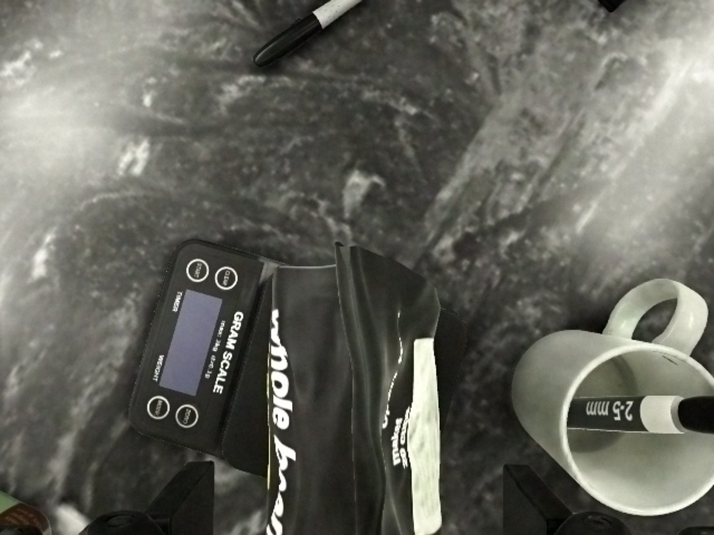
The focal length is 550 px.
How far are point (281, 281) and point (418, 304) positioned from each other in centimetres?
5.1

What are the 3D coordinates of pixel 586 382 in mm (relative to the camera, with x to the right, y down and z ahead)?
(146, 73, 350)

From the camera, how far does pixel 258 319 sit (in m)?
0.336

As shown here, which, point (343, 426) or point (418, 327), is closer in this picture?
point (343, 426)

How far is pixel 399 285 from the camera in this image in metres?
0.166

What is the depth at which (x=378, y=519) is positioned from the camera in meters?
0.126

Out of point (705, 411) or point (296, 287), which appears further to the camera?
point (705, 411)

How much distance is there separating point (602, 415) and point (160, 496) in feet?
0.816

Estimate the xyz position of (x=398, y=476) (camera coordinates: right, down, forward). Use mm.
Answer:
(14, 72, 189)

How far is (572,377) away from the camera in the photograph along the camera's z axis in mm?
266

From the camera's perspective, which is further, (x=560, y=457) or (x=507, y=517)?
(x=560, y=457)

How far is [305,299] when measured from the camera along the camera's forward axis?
0.636 feet

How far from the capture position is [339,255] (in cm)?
13.6

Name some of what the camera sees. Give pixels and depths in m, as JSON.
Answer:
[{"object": "black packet", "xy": [343, 426], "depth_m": 0.172}, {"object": "marker", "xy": [328, 10], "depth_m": 0.358}]

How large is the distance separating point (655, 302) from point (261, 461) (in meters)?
0.255

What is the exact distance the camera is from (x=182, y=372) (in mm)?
350

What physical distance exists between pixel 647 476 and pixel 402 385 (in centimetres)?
18.7

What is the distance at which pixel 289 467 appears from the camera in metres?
0.200
